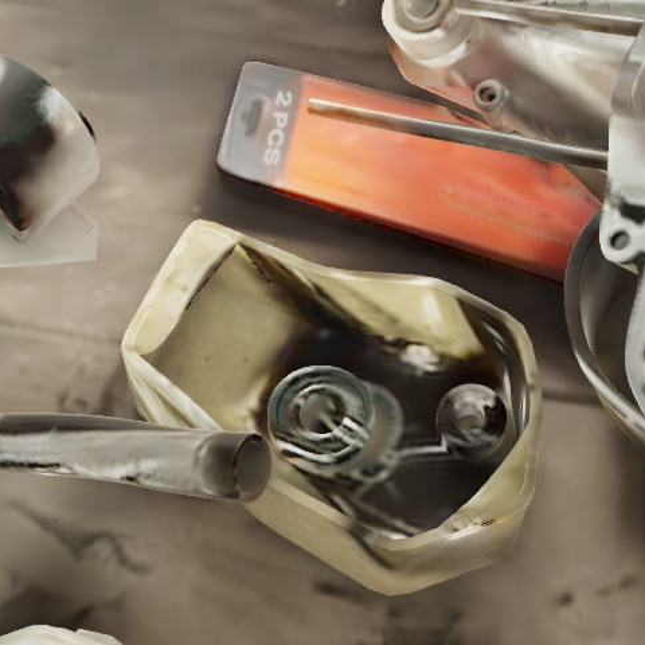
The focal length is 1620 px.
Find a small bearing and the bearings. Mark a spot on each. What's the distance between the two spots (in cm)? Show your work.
Small bearing: at (452, 413), depth ≈ 67.8 cm
Bearings: at (294, 445), depth ≈ 67.3 cm
Offset across the image ≈ 6.7 cm
Depth offset = 67.8 - 67.3 = 0.5 cm
Distance = √(offset across the image² + depth offset²) = √(6.7² + 0.5²) = 6.7 cm
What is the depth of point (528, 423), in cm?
63.8
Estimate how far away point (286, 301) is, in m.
0.705
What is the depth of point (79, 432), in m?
0.624
